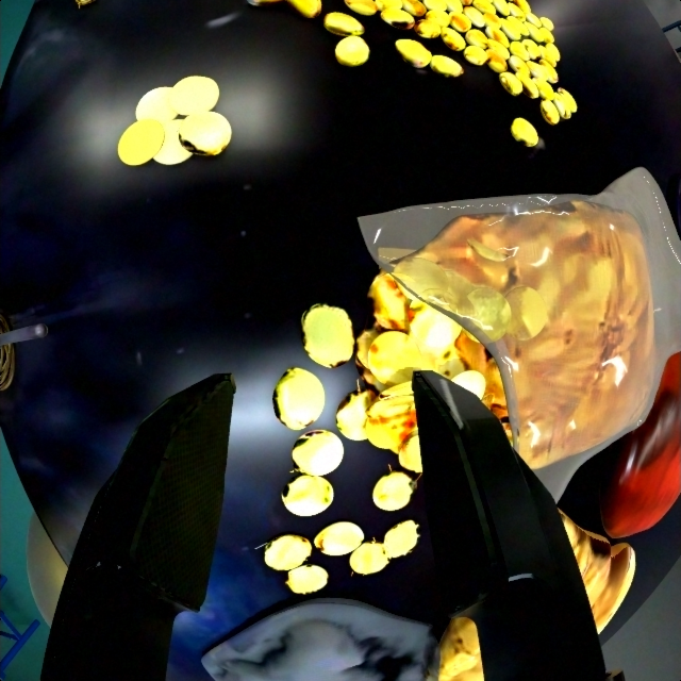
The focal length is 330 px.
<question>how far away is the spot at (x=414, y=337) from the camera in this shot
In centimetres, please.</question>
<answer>19.3 cm</answer>
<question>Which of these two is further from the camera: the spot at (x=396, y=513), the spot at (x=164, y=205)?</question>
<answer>the spot at (x=396, y=513)</answer>
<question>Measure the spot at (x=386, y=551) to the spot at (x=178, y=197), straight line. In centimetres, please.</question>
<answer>28.2 cm</answer>
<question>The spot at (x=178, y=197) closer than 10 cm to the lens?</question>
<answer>no</answer>
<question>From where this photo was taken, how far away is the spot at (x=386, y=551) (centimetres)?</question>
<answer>21.6 cm</answer>
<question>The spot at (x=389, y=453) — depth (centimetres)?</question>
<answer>21.3 cm</answer>
